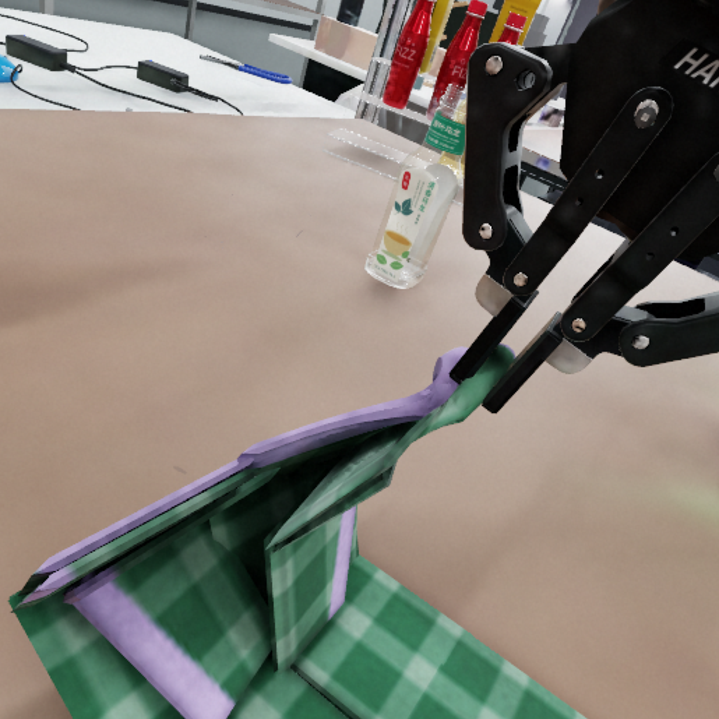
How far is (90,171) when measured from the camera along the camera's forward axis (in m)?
0.715

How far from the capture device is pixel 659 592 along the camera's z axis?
0.399 m

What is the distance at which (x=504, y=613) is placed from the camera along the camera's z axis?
341 millimetres

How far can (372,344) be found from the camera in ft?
1.867

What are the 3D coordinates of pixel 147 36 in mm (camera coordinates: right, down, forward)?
(-556, -829, 1640)

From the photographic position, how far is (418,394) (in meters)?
0.238

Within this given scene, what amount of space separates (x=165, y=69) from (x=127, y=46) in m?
0.329

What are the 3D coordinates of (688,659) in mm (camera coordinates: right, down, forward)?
(196, 180, 356)

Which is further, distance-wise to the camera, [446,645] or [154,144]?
[154,144]

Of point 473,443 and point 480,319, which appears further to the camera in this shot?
point 480,319

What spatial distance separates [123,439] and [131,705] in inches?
7.09

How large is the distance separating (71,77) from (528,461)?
104.7 centimetres

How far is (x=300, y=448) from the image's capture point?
0.241 metres

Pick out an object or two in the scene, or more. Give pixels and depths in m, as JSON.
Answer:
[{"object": "power brick", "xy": [41, 56], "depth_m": 1.068}, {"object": "clear bottle", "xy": [429, 210], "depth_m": 0.652}, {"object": "red bottle", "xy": [408, 42], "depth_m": 1.110}]

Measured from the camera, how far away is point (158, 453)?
1.191ft

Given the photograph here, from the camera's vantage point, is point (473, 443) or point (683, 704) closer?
point (683, 704)

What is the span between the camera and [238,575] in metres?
0.257

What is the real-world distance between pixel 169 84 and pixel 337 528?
117.7cm
